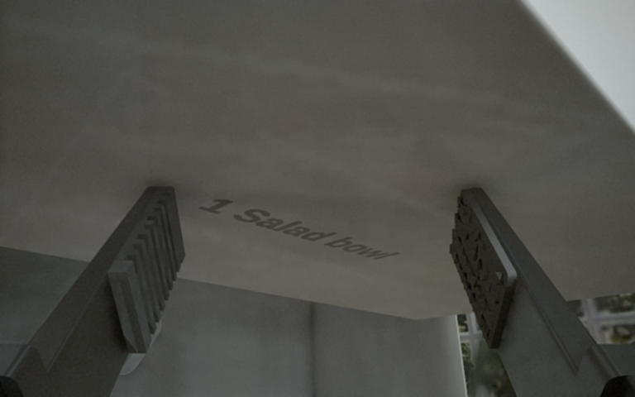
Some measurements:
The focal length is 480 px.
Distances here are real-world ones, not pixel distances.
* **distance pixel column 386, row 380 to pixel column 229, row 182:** 0.418 m
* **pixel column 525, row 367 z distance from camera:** 0.097 m
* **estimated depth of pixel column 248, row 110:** 0.097 m
